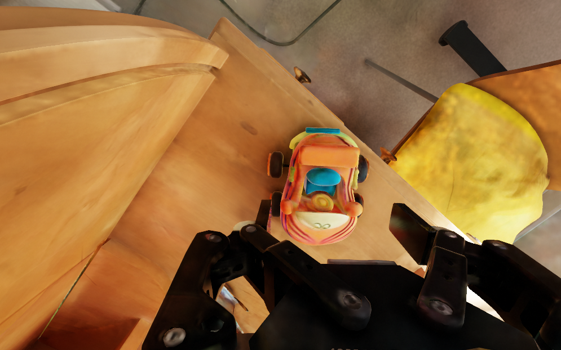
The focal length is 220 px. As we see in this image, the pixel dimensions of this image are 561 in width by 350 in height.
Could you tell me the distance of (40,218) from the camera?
0.131 meters

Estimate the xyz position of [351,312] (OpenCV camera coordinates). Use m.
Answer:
(0.020, 0.039, 0.063)

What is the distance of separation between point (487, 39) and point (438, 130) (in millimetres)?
699

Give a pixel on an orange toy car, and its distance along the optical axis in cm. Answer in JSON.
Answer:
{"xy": [317, 199], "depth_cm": 20.7}

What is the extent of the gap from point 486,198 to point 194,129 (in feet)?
1.925

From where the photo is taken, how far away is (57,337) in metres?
0.322

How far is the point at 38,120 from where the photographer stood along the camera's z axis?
85 mm

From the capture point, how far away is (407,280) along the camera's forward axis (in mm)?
84

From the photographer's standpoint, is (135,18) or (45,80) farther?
(135,18)

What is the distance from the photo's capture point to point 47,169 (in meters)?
0.108

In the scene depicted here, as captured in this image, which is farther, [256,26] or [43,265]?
[256,26]

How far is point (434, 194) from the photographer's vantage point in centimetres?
48.9

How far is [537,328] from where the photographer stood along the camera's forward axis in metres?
0.083

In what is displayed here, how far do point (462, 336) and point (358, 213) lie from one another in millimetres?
137

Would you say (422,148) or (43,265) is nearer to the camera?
(43,265)

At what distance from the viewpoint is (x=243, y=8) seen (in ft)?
2.680

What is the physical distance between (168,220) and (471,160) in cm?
56.7

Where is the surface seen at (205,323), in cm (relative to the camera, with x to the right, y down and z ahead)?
(-2.2, 4.4, 6.6)
